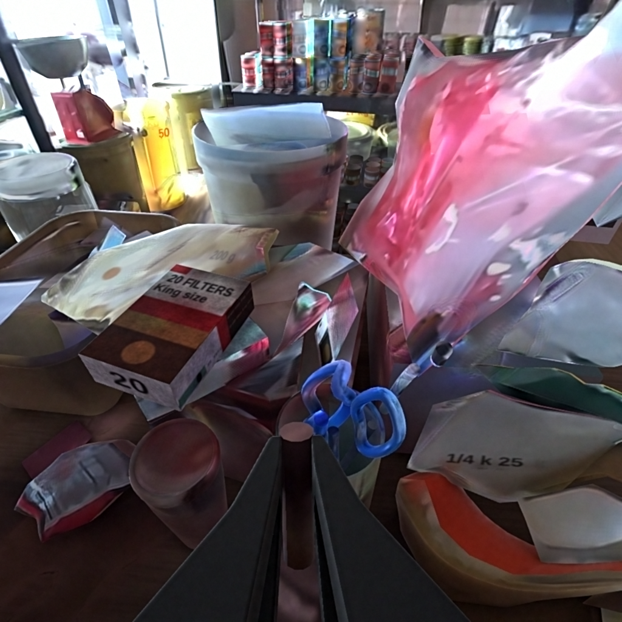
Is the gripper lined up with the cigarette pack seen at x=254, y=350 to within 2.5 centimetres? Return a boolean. false
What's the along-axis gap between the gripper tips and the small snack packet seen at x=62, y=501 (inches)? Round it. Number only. 5
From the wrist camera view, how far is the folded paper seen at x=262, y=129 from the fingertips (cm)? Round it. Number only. 38
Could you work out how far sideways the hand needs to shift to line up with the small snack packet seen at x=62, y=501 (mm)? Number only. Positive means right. -180
